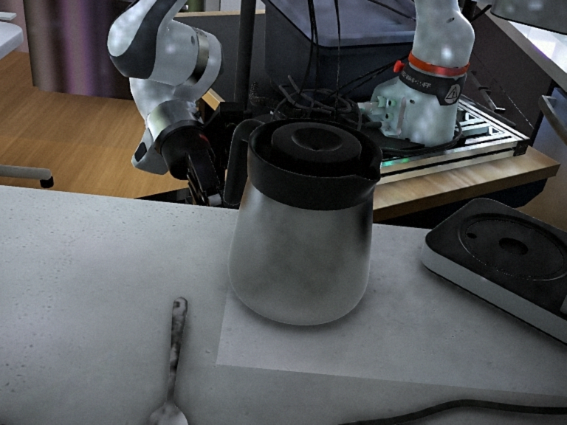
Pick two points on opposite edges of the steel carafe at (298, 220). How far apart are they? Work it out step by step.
Actual span ≈ 13.7 cm
Endpoints: (237, 213), (372, 229)
Apparent span = sqrt((372 - 237)^2 + (229 - 213)^2) = 136 px
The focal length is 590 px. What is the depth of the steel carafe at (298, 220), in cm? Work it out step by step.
Depth = focal length * actual span / apparent span = 590 * 13.7 / 136 = 59.4 cm
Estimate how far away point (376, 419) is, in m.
0.511
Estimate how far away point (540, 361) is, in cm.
60.6
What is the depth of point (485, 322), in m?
0.648
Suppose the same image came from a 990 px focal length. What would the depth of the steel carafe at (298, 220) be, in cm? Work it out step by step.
Depth = focal length * actual span / apparent span = 990 * 13.7 / 136 = 99.7 cm
